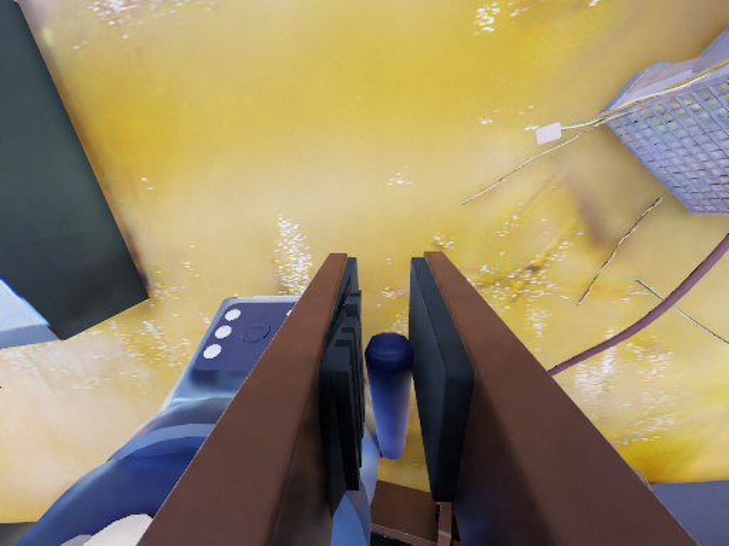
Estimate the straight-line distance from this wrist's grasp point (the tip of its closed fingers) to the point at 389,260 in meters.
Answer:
0.128

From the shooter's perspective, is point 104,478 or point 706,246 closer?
point 104,478

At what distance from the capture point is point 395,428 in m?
0.091

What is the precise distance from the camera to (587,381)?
0.711ft

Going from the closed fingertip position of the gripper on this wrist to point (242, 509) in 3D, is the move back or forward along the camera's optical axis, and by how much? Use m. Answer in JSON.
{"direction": "back", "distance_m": 0.049}

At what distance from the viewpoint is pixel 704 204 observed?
0.536 feet

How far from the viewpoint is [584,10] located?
148 millimetres

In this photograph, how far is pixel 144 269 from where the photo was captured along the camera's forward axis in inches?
8.07

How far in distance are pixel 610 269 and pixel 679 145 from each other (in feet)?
0.257

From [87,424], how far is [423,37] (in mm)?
406

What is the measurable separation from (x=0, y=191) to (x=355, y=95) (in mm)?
189

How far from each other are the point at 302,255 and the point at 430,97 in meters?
0.127

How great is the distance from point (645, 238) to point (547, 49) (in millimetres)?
134

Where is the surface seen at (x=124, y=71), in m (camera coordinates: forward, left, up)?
(0.167, 0.144, 0.121)

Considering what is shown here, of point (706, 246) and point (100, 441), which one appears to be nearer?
point (706, 246)

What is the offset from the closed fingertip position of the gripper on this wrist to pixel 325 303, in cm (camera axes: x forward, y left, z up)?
(-2.5, 1.1, 0.3)

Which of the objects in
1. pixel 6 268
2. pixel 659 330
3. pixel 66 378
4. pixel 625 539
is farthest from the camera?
pixel 66 378

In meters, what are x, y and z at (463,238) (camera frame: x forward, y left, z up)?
(0.187, -0.067, 0.024)

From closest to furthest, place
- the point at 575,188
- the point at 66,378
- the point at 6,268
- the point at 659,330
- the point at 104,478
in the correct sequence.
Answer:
the point at 104,478 < the point at 6,268 < the point at 575,188 < the point at 659,330 < the point at 66,378

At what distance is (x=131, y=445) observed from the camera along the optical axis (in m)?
0.092

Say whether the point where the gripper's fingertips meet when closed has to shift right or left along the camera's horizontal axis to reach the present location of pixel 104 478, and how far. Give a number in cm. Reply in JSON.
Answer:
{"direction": "left", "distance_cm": 8.5}

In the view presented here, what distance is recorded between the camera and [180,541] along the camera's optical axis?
17mm

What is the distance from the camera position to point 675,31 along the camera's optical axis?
149 mm

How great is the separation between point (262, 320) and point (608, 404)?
27.2 cm

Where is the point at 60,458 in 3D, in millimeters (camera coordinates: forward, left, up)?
(270, 295, -180)

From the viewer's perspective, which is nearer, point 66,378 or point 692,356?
point 692,356

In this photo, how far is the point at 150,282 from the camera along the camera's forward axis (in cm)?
20.8
